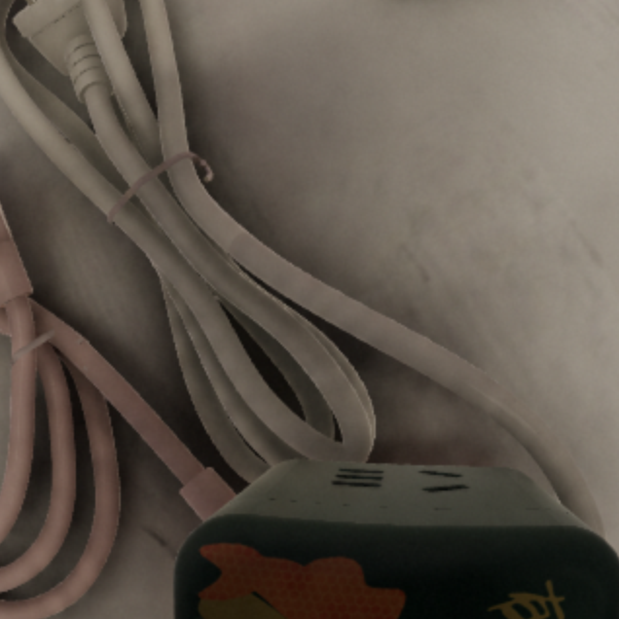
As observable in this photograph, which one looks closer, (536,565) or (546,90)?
(536,565)

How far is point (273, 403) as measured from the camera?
143 millimetres

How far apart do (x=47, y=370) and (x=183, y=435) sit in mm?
39

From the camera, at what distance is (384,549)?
71 mm

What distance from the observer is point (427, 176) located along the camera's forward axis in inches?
6.35

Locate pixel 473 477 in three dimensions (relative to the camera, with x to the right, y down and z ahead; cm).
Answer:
(2.8, 3.0, 10.8)

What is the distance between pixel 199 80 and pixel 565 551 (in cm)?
15.3

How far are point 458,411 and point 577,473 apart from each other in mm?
45

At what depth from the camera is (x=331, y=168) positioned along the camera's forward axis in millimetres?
165

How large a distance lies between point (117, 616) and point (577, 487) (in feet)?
0.420

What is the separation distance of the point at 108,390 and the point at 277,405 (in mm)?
43

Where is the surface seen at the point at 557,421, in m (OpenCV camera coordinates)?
(0.062, 0.030, 0.152)

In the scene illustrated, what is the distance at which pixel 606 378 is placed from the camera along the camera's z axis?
15.1 centimetres

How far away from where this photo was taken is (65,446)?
6.19 inches

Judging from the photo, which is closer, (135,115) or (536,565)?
(536,565)

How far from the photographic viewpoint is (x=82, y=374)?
6.39 inches

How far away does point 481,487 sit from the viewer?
9.9 cm

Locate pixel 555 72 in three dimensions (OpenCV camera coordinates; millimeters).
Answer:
(68, -65, 159)

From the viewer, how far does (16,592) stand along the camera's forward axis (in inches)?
6.61

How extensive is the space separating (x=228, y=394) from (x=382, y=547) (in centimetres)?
8.3
